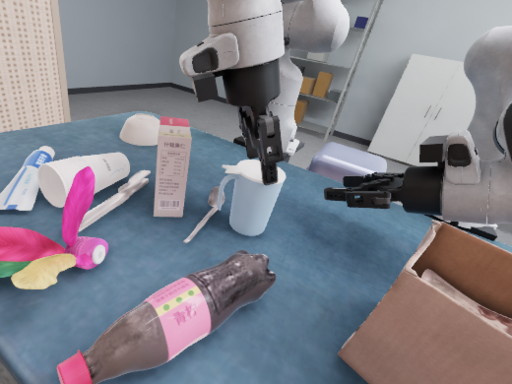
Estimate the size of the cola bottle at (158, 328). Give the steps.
Physical span ≈ 21.2 cm
Edge pixels: (90, 374), (267, 257)
Span in pixels = √((267 − 90)² + (374 − 257)²) = 212 px
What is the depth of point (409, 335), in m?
0.239
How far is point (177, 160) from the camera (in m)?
0.427
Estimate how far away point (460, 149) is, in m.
0.361
